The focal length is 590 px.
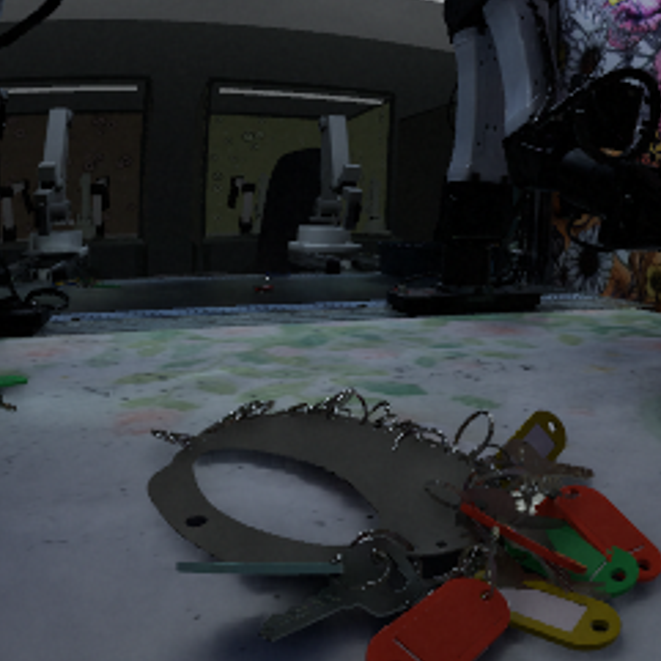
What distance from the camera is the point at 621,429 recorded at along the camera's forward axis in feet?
0.98

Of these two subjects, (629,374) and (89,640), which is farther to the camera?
(629,374)

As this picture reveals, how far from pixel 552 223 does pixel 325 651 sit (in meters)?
1.02

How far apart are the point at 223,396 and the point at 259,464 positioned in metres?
0.11

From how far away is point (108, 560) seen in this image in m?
0.19

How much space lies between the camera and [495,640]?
141 mm

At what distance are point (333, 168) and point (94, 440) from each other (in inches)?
42.47

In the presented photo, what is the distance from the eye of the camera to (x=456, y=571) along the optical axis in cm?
16.4

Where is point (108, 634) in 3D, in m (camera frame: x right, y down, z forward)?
(-0.068, 0.085, 0.149)

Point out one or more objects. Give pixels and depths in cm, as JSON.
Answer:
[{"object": "silver metal key holder", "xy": [448, 623], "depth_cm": 14.2}]

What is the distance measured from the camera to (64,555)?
0.19 meters

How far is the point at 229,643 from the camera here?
0.488 ft

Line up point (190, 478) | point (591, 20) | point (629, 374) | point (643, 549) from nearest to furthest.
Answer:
point (643, 549), point (190, 478), point (629, 374), point (591, 20)

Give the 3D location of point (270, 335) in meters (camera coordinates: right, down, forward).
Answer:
(-0.058, 0.005, 0.570)

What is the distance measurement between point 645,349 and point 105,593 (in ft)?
1.63

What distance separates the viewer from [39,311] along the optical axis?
0.58 meters

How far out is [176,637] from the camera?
15.0 cm

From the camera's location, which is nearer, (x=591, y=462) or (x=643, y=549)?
(x=643, y=549)
